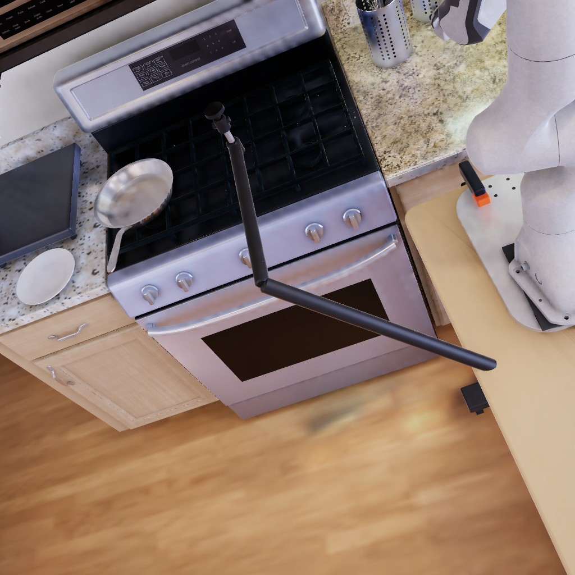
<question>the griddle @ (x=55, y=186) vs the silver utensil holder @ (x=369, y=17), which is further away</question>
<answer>the griddle</answer>
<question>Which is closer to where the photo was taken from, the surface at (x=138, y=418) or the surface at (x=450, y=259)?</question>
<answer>the surface at (x=450, y=259)</answer>
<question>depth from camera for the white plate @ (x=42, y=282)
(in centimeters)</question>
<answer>177 cm</answer>
